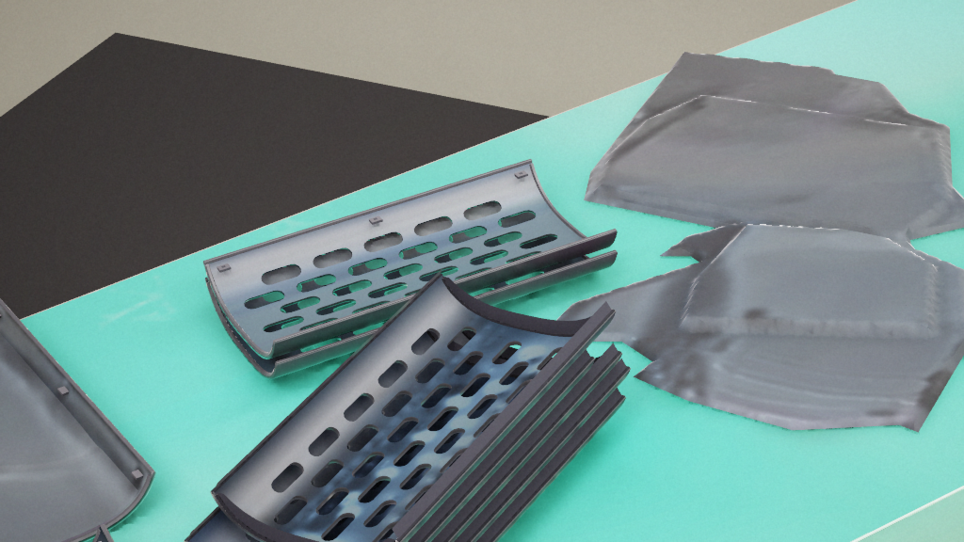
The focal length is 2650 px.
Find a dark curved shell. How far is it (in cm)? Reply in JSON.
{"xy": [520, 182], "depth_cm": 135.2}
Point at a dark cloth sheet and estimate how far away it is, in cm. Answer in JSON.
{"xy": [714, 326], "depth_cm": 125.9}
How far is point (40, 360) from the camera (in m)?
1.252
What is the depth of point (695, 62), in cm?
149.6
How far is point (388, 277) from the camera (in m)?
1.321
